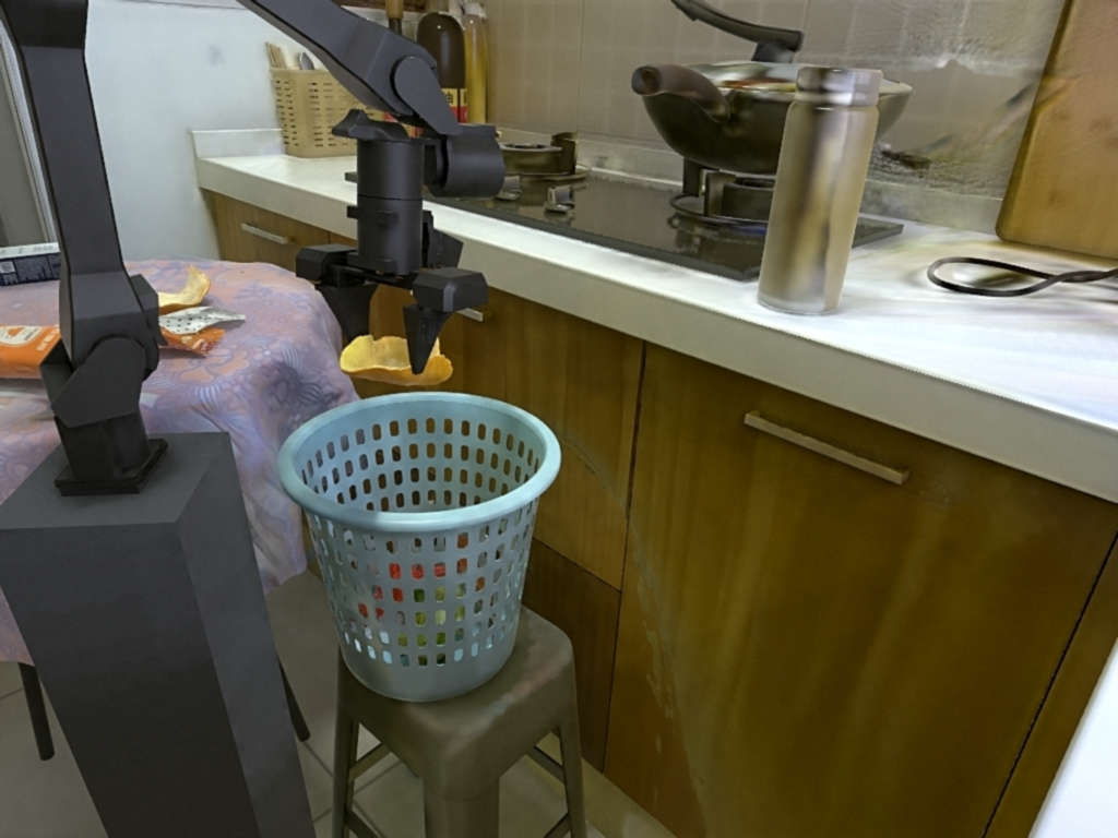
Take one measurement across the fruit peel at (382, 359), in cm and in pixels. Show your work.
Real size ≈ 10.4 cm
Edges: (339, 358), (450, 363)
Size in the image = √((450 − 339)² + (363 − 358)²) = 111 px
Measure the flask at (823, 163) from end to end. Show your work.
Real size ≈ 19.6 cm
Edges: (799, 312), (840, 67)
Size in the image = √((840 − 799)² + (312 − 67)²) = 248 px
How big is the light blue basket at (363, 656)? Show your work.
Real size ≈ 33.8 cm
Edges: (393, 393), (496, 673)
Size in the image = √((496 − 393)² + (673 − 393)²) = 298 px
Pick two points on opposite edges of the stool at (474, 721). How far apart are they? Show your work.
Real size ≈ 29.5 cm
Edges: (335, 721), (578, 721)
Size in the image = 578 − 335 = 243 px
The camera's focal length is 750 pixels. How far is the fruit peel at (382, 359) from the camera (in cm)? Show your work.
Depth = focal length × real size / size in the image = 750 × 10.4 / 111 = 70.3 cm
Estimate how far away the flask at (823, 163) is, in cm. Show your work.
Depth = focal length × real size / size in the image = 750 × 19.6 / 248 = 59.3 cm
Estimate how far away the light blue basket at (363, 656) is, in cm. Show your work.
Depth = focal length × real size / size in the image = 750 × 33.8 / 298 = 85.1 cm
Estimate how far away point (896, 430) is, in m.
0.611
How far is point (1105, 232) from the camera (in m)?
0.922
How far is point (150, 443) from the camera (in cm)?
63.4
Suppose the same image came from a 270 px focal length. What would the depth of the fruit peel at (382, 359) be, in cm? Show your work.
Depth = focal length × real size / size in the image = 270 × 10.4 / 111 = 25.3 cm
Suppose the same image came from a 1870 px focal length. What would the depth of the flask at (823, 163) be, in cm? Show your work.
Depth = focal length × real size / size in the image = 1870 × 19.6 / 248 = 147.8 cm
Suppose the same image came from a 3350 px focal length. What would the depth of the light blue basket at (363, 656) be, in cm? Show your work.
Depth = focal length × real size / size in the image = 3350 × 33.8 / 298 = 380.0 cm
